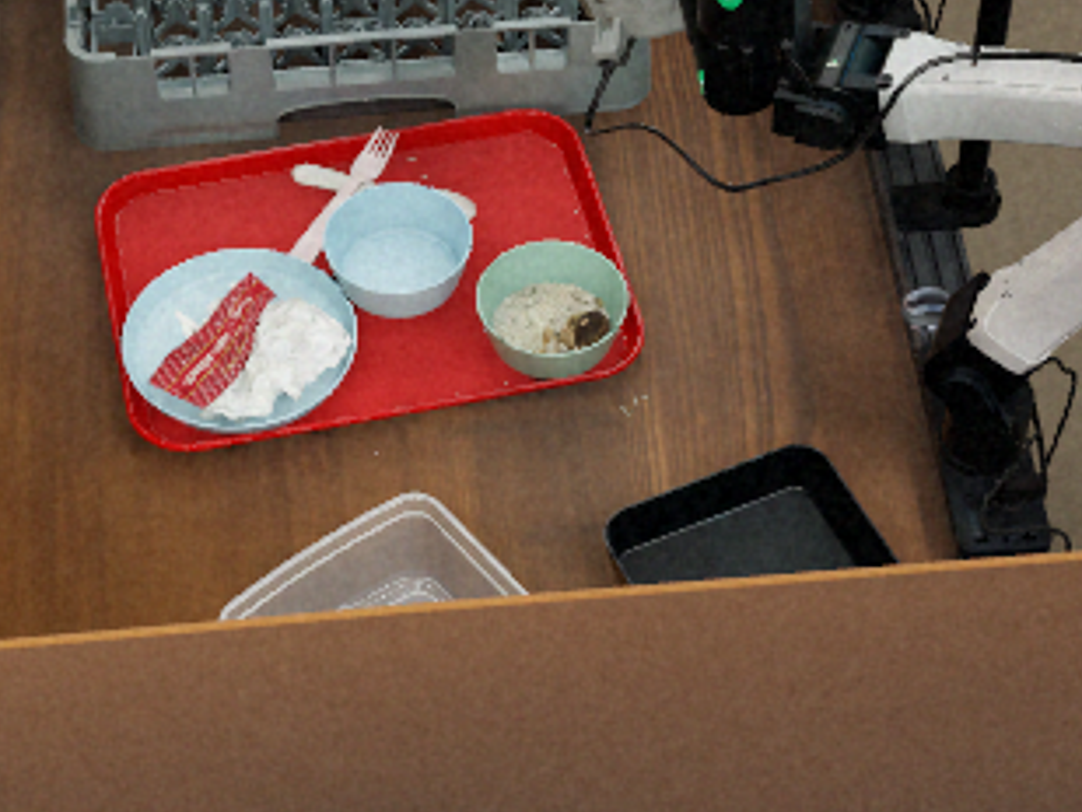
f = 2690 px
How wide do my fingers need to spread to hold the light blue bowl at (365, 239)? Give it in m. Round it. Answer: ~0.1 m.
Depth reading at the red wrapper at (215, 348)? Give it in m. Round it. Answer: ~2.1 m.
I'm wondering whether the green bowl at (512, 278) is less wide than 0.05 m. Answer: No.
